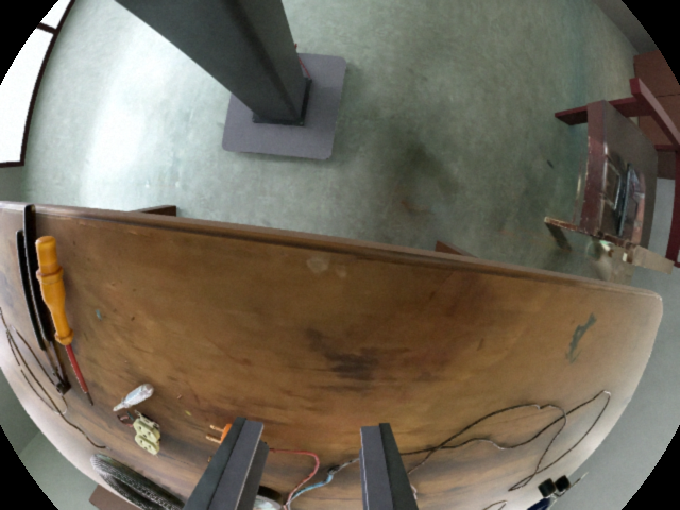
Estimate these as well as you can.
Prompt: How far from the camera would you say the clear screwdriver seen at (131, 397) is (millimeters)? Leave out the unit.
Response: 181

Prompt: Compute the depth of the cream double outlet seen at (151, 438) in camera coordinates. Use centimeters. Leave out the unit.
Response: 19.2

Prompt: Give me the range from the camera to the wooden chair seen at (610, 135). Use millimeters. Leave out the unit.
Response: 533

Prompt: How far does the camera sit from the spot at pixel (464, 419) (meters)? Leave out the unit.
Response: 0.203

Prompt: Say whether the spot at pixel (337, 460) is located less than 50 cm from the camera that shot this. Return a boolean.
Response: True

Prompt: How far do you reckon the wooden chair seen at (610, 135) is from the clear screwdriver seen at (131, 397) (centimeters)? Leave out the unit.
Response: 143.1

